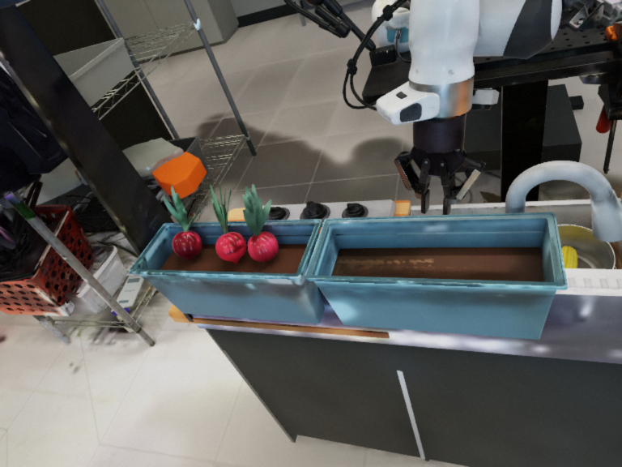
In reality, the blue planter located at (369, 263) is 14.1 cm wide.
Seen from the camera, the gray faucet spout lies at a depth of 44.1 cm.
The radish located at (227, 249) and the blue planter located at (369, 263) sit about 18.9 cm from each other.
